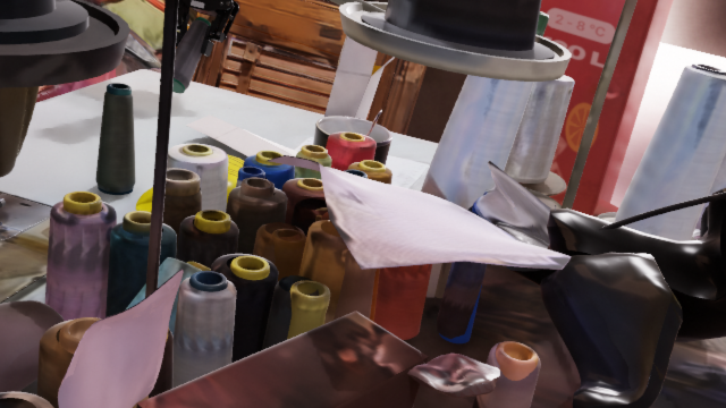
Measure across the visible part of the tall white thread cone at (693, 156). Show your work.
Real size ≈ 6.3 cm
Endpoints: (652, 137), (719, 168)
Apparent size = √((719 - 652)² + (168 - 137)²) = 74 px
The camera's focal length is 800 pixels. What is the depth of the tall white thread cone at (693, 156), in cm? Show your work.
Depth = focal length · real size / apparent size = 800 · 6.3 / 74 = 68.1 cm
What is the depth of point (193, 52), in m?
1.07
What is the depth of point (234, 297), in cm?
46.6
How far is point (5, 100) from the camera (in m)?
0.62
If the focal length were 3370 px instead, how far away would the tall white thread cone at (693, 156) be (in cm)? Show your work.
Depth = focal length · real size / apparent size = 3370 · 6.3 / 74 = 286.9 cm
